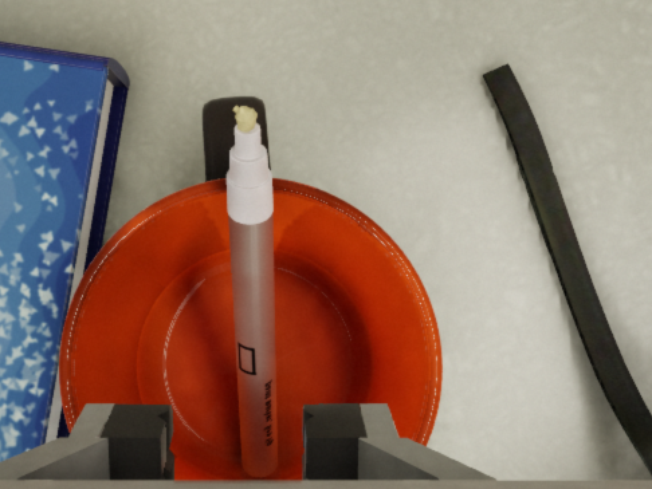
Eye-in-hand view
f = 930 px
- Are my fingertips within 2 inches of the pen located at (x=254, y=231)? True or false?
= false
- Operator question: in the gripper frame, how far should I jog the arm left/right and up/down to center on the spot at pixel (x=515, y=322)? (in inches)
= right: 3.3, down: 0.7
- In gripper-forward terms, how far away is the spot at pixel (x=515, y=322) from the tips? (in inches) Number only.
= 5.3
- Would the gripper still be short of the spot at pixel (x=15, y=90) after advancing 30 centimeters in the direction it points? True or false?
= false
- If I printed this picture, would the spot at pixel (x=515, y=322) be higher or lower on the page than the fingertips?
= higher
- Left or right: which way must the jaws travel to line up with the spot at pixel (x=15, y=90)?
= left
